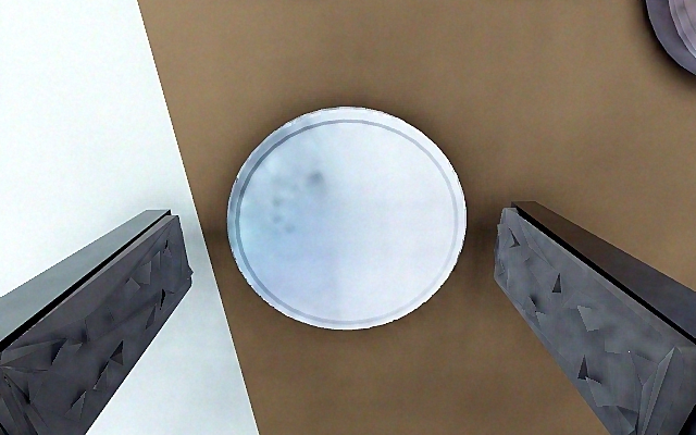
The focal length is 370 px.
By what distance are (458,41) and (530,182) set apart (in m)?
0.033

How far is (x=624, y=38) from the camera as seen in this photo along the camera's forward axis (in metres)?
0.070

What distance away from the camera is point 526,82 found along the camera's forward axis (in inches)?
2.86

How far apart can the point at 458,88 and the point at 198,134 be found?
0.174 ft

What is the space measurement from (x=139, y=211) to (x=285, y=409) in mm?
66

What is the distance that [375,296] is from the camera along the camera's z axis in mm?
83

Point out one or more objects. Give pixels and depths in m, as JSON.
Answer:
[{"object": "white disc", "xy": [295, 214], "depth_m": 0.075}]

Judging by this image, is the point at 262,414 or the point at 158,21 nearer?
the point at 158,21

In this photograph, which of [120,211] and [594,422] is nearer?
[120,211]

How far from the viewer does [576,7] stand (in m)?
0.068

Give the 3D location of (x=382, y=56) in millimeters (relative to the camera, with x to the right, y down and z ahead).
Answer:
(7, -31, 70)

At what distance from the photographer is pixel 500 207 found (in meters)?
0.082

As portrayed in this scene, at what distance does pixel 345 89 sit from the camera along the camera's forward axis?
0.072 m

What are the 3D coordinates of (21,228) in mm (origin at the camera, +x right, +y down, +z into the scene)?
(-73, 3, 82)

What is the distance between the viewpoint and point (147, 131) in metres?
0.075

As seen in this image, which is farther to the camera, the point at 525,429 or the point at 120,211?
the point at 525,429

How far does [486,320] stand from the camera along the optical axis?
9.3 centimetres

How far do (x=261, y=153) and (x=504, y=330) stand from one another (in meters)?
0.074
